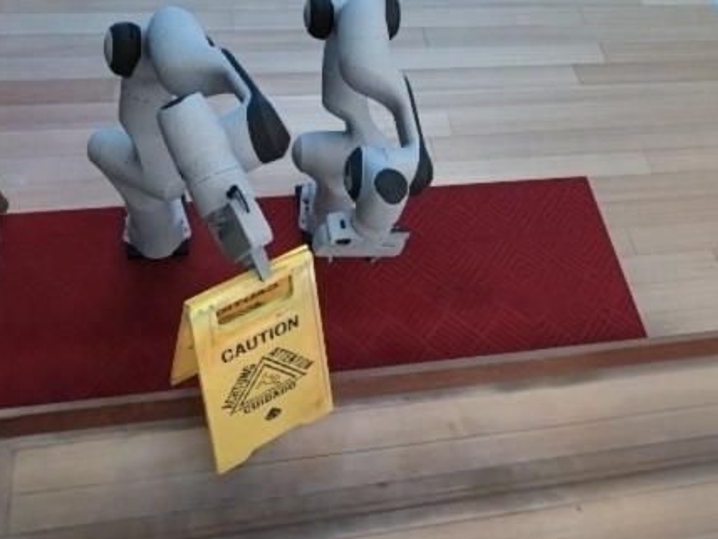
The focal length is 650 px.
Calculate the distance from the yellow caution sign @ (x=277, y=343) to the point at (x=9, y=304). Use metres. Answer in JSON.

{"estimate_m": 1.0}

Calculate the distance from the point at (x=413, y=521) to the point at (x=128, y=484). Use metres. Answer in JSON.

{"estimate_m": 0.6}

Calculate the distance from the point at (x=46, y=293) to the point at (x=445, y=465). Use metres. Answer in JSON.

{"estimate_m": 1.1}

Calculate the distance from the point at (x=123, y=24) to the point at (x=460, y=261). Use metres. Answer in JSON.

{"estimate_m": 1.1}

